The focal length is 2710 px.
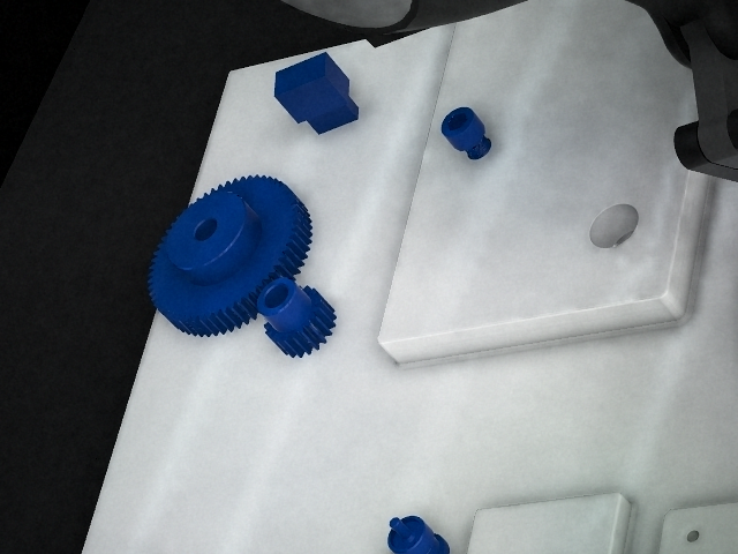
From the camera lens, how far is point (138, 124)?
1045 mm

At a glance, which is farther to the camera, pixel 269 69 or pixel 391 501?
pixel 269 69

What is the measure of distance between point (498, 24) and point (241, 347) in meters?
0.14

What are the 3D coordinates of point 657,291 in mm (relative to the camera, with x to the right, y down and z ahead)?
(87, 4, 818)

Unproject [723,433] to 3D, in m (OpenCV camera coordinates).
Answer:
(0.103, 0.045, 0.790)

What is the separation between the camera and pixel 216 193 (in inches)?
37.36

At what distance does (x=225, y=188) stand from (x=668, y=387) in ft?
0.71

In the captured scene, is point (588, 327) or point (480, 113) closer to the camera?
point (588, 327)

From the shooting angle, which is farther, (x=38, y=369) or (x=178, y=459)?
(x=38, y=369)

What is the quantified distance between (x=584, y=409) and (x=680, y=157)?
0.14 m

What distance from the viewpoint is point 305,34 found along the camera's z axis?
1022mm

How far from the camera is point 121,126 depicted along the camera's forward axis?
105.0cm

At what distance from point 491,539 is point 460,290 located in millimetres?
96

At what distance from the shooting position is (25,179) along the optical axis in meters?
1.06

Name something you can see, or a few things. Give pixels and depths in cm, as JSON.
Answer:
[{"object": "small blue gear", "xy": [284, 305], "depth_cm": 89.4}, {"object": "large blue gear", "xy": [220, 232], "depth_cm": 93.5}, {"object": "small blue bolt", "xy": [462, 125], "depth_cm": 88.7}]

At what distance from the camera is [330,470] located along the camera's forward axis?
0.87 meters

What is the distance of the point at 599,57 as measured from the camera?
89.5cm

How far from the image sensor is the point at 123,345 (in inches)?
38.21
